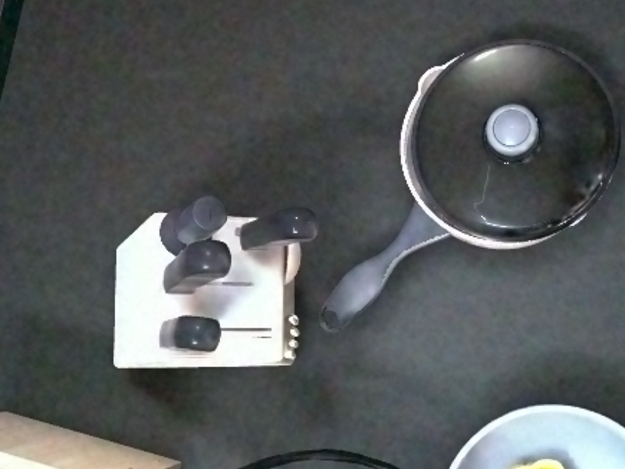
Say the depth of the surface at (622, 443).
I'd estimate 41.6 cm.
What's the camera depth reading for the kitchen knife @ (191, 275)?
About 33.3 cm.
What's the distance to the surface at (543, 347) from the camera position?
Maybe 45.8 cm.
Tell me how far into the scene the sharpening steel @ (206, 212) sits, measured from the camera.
Its depth is about 33.0 cm.
